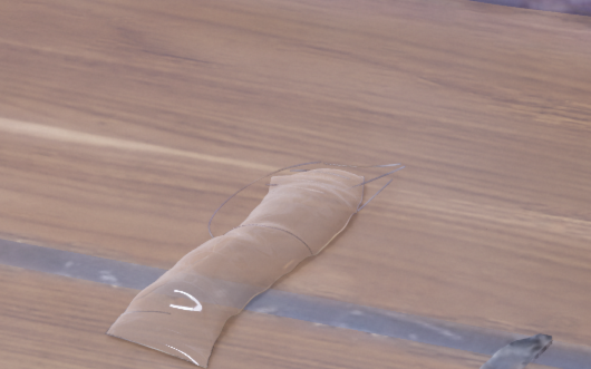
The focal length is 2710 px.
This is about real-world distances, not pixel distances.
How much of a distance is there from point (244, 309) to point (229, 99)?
6.75 inches

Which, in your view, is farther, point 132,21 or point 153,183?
point 132,21

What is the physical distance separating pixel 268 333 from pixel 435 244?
0.315 feet

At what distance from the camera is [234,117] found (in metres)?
1.290

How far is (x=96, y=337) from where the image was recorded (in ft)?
3.766

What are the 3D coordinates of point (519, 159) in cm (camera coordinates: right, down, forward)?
(10.3, -1.1, 125.0)

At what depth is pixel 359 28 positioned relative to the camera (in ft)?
4.446

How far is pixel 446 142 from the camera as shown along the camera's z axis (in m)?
1.265

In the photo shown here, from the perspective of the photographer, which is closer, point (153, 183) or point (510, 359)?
point (510, 359)

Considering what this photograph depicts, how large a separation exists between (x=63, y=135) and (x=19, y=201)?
0.187ft

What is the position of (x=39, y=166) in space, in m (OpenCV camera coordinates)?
(-0.119, -0.008, 1.260)

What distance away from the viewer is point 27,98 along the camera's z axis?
1311mm

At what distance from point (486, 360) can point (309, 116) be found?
0.208 m

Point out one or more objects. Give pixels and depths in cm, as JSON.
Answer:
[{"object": "clear plastic packet", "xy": [302, 206], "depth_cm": 119.5}]

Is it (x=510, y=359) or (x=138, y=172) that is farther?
(x=138, y=172)

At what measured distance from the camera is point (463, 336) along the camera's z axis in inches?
44.82

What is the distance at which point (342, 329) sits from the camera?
1146 mm

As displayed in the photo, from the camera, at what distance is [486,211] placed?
121.6cm
